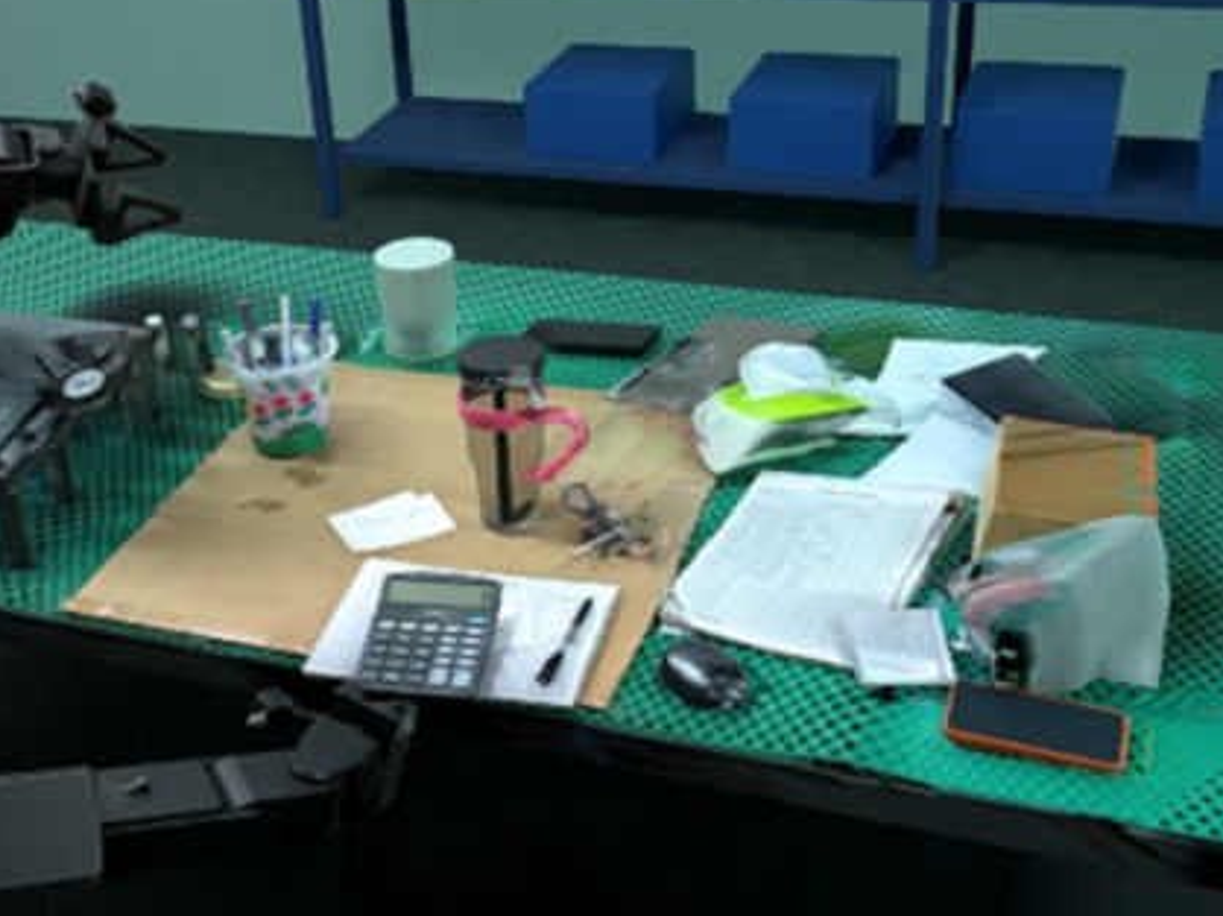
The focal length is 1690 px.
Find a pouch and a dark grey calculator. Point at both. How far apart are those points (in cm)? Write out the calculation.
Pouch: pixel (1066, 642), depth ≈ 149.4 cm
Dark grey calculator: pixel (437, 639), depth ≈ 160.2 cm
Offset in the image plane ≈ 55.8 cm
Depth offset = 160.2 − 149.4 = 10.8 cm
Distance = √(offset in the image plane² + depth offset²) = √(55.8² + 10.8²) = 56.8 cm
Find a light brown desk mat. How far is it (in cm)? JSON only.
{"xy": [250, 589], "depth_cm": 175.1}
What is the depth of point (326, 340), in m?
1.959
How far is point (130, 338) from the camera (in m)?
2.037
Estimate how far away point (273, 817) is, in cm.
134.9
